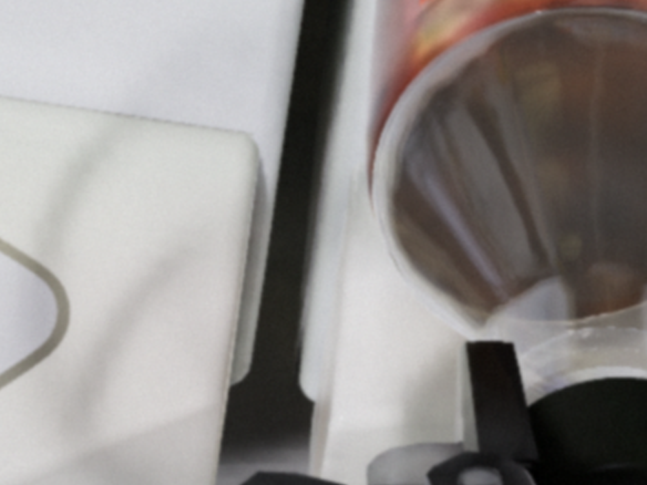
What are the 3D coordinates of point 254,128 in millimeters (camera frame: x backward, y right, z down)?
(-401, -22, -37)

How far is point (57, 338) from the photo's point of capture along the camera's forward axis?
368mm

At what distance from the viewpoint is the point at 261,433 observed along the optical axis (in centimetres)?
79.4

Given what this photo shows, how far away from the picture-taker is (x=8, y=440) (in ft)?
1.170

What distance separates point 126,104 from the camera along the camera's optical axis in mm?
397

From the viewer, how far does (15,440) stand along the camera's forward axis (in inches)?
14.05

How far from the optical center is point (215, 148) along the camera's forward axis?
0.396 meters

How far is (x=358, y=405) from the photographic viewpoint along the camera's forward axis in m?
0.379

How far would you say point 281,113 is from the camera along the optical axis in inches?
15.79

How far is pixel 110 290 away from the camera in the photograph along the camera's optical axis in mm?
376
